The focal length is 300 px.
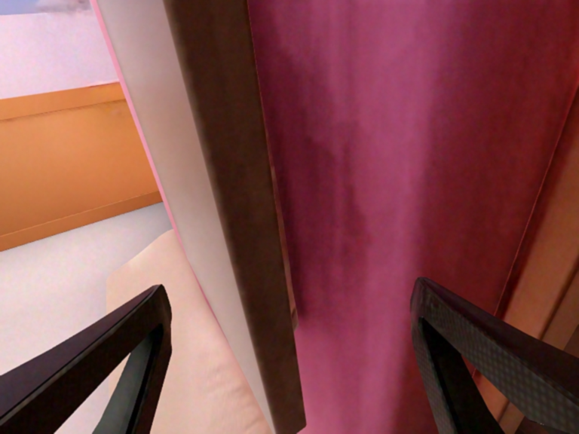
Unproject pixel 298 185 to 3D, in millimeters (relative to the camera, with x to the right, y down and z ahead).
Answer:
(5, -17, 158)

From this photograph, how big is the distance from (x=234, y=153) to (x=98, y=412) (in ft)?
4.339

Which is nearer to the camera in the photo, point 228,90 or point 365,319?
point 228,90

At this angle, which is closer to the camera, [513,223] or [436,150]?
[436,150]

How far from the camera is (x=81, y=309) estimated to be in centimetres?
148.8

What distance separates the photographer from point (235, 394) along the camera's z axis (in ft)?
2.556

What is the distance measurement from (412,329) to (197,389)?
91.3 centimetres

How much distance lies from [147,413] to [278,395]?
0.067m

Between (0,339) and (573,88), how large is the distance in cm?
203.1

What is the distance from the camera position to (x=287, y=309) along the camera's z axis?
0.110m

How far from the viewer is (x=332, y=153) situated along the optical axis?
13.6 centimetres

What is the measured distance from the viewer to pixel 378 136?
5.20 inches

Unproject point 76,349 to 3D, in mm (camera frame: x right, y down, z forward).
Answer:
(-43, 27, 60)

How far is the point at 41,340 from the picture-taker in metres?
1.338

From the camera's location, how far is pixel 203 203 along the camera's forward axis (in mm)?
95

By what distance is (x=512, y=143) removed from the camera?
17.2 cm

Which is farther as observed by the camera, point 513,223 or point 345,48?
point 513,223

